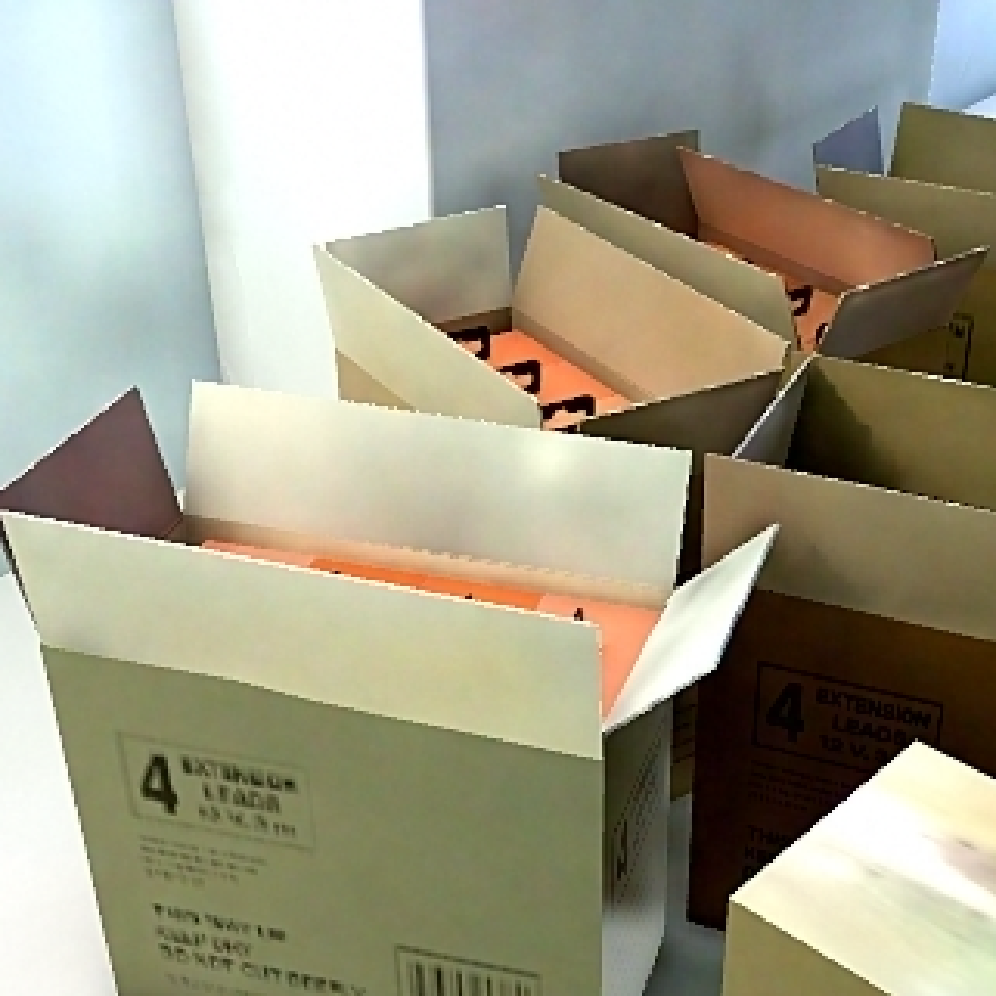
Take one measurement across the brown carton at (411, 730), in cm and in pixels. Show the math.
Real size ≈ 25.6 cm
Edge pixels: (40, 647), (669, 788)
Size in pixels = √((669 - 40)² + (788 - 647)²) = 645 px
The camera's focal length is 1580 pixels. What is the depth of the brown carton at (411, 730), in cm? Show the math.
Distance = focal length · real size / size in pixels = 1580 · 25.6 / 645 = 62.7 cm
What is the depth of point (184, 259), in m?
1.065
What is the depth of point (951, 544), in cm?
61.0
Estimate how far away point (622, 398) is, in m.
0.836
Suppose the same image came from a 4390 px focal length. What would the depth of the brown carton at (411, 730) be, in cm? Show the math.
Distance = focal length · real size / size in pixels = 4390 · 25.6 / 645 = 174.2 cm
